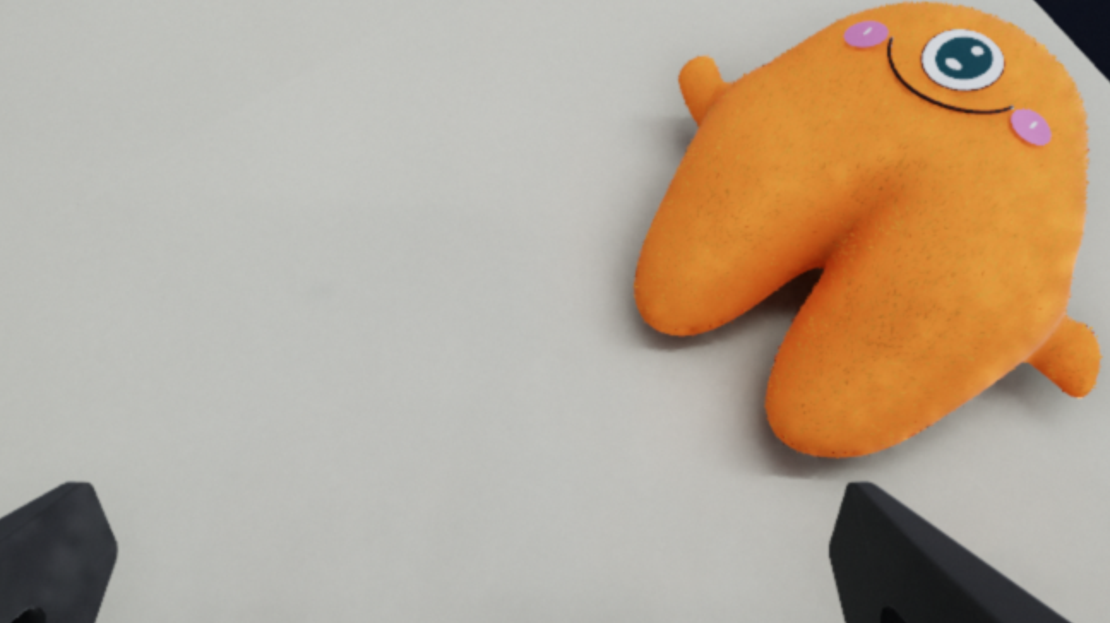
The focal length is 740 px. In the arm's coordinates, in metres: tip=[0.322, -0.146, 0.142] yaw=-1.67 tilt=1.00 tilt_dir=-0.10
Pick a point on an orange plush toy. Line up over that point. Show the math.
Orange plush toy: pixel (910, 136)
Where the gripper would land: (494, 563)
Offset right in the picture ≈ 0.084 m
Offset up in the picture ≈ 0.076 m
Picture right, in the arm's axes = (cos(yaw), sin(yaw)) = (cos(-1.67), sin(-1.67)) = (-0.099, -0.995)
Picture up, in the arm's axes = (-sin(yaw), cos(yaw)) = (0.995, -0.099)
Move = offset right × picture right + offset up × picture up = 0.084 × (-0.099, -0.995) + 0.076 × (0.995, -0.099) = (0.067, -0.091) m
New position = tip + move = (0.322, -0.146) + (0.067, -0.091) = (0.389, -0.237) m
Length of the move = √(0.067² + (-0.091)²) = 0.113 m
Lined up before moving (within 0.02 m)? 0.113 ≥ 0.02, so no
